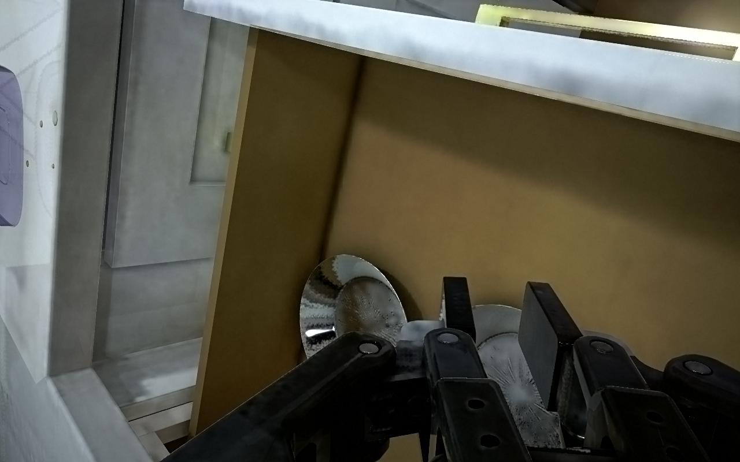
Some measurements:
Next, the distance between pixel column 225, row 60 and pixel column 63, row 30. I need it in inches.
My estimate is 5.3 inches.
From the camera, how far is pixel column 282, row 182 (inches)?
It's roughly 17.1 inches from the lens.
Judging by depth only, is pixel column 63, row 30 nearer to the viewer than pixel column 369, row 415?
no
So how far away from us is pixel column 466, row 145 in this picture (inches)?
15.0 inches from the camera.
